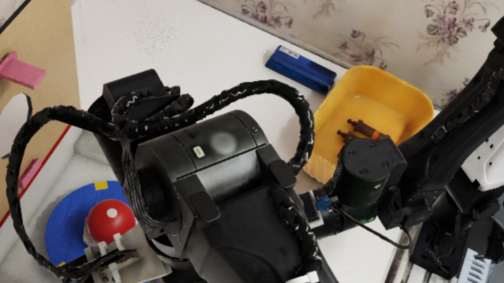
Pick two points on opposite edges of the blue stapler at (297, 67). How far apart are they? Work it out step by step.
True size ~ 12.1 cm
Endpoints: (271, 55), (332, 85)
Size in pixels = sqrt((332 - 271)**2 + (85 - 55)**2) = 68 px
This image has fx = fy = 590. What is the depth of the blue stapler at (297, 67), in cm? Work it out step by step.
Distance from the camera = focal length * true size / size in pixels = 590 * 12.1 / 68 = 105.0 cm
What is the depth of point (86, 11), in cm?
108.9
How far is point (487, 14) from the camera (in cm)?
101.9
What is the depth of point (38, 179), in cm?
81.4
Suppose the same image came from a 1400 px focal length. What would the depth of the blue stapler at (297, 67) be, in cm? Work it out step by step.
Distance from the camera = focal length * true size / size in pixels = 1400 * 12.1 / 68 = 249.1 cm
